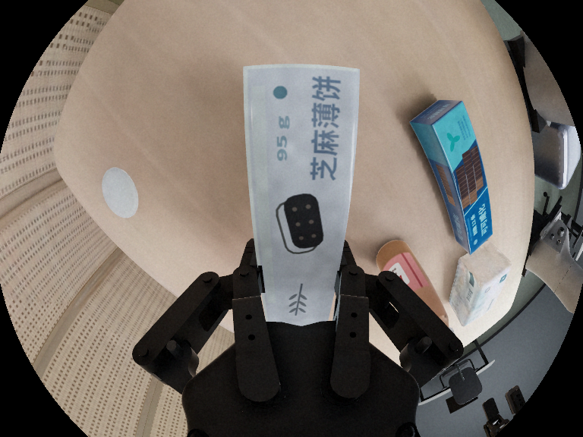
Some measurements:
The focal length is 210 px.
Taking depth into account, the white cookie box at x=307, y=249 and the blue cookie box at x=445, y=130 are 17.8 cm apart.
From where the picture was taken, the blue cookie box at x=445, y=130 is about 14.6 cm away.
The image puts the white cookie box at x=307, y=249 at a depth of 9.9 cm.
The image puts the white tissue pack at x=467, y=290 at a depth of 25.6 cm.
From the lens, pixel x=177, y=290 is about 29.8 cm away.
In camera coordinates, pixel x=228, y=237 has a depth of 24.6 cm.
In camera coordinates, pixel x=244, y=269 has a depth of 9.8 cm.
